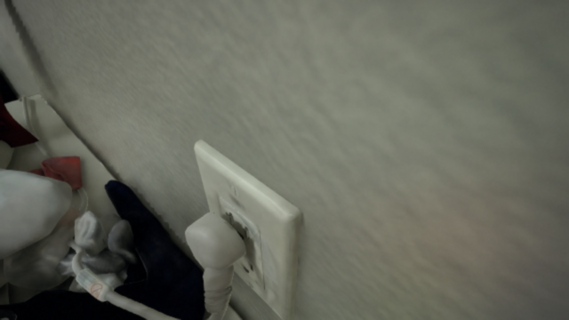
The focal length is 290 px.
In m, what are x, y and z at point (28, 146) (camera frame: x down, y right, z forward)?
(-0.023, -0.432, 0.490)

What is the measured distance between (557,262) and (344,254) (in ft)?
0.216

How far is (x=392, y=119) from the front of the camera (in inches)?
2.78

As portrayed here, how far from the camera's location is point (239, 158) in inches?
5.39

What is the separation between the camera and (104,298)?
225 millimetres

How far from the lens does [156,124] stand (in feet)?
0.648

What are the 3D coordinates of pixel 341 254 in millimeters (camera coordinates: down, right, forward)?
(38, 23, 116)

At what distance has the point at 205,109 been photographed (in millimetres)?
136

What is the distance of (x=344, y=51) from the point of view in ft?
0.232

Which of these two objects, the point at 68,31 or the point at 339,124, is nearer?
the point at 339,124

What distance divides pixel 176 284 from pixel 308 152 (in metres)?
0.256

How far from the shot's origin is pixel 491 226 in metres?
0.066

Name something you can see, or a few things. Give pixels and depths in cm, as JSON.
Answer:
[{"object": "wall socket", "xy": [276, 237], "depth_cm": 13.4}, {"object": "white plug", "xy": [214, 230], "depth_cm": 14.1}]

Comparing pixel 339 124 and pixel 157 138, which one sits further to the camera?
pixel 157 138

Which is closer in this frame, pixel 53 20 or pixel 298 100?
pixel 298 100

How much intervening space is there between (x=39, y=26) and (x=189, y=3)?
1.035ft

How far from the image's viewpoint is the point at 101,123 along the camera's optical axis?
1.088 feet
